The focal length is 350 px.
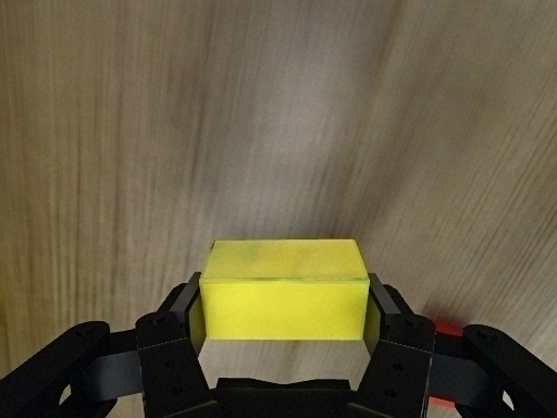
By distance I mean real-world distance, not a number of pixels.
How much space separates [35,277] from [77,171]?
0.070 m

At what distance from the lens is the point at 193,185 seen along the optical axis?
0.166 metres

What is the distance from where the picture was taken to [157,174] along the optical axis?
16.4cm

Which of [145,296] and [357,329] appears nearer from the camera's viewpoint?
[357,329]

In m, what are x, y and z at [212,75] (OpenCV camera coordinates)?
(-0.027, -0.055, 0.146)

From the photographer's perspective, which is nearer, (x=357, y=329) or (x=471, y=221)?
(x=357, y=329)

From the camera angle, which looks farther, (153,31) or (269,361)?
(269,361)

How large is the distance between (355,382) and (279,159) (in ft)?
0.486

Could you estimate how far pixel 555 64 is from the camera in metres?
0.142

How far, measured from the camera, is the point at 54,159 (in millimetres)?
162

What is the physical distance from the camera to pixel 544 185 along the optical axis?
6.40 inches

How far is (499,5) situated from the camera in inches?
5.27

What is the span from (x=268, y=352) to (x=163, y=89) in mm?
152

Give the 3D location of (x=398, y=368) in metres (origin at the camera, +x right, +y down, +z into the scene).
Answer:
(0.027, 0.036, 0.079)

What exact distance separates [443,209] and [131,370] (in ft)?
0.478

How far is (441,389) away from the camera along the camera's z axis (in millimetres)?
100

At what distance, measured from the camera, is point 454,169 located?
160 mm
